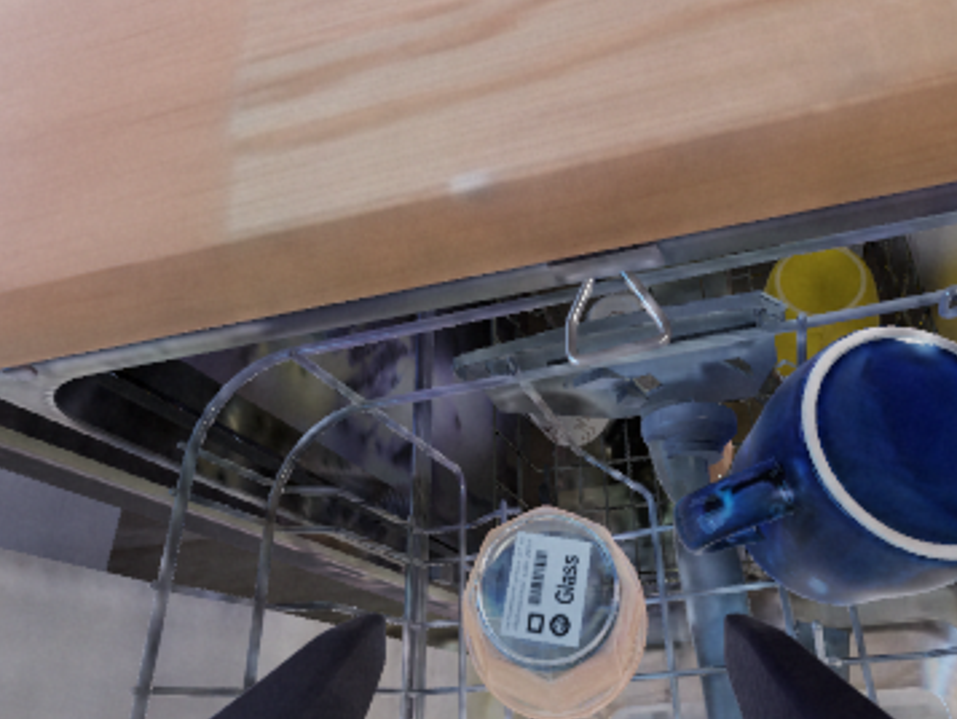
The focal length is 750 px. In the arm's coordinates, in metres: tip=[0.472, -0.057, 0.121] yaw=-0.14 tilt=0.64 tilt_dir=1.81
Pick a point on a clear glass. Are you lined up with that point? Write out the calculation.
Clear glass: pixel (566, 610)
Where the gripper would land if it went straight down: (670, 680)
Error right in the image ≈ -0.014 m
Error up in the image ≈ 0.014 m
Image right, in the arm's axes = (cos(yaw), sin(yaw)) = (cos(-0.14), sin(-0.14)) = (0.990, -0.140)
Image up, in the arm's axes = (-sin(yaw), cos(yaw)) = (0.140, 0.990)
Move = error right × image right + error up × image up = -0.014 × (0.990, -0.140) + 0.014 × (0.140, 0.990) = (-0.012, 0.016) m
Goal = tip + move = (0.472, -0.057) + (-0.012, 0.016) = (0.460, -0.041) m
Distance to move = √((-0.012)² + 0.016²) = 0.02000 m
Lined up (within 0.02 m)? 0.02000 ≥ 0.02, so no
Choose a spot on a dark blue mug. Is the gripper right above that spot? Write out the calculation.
Dark blue mug: pixel (843, 473)
Where the gripper would land if it went straight down: (670, 680)
Error right in the image ≈ 0.078 m
Error up in the image ≈ 0.054 m
Image right, in the arm's axes = (cos(yaw), sin(yaw)) = (cos(-0.14), sin(-0.14)) = (0.990, -0.140)
Image up, in the arm's axes = (-sin(yaw), cos(yaw)) = (0.140, 0.990)
Move = error right × image right + error up × image up = 0.078 × (0.990, -0.140) + 0.054 × (0.140, 0.990) = (0.085, 0.043) m
Goal = tip + move = (0.472, -0.057) + (0.085, 0.043) = (0.557, -0.014) m
Distance to move = √(0.085² + 0.043²) = 0.095 m
Lined up (within 0.02 m)? 0.095 ≥ 0.02, so no
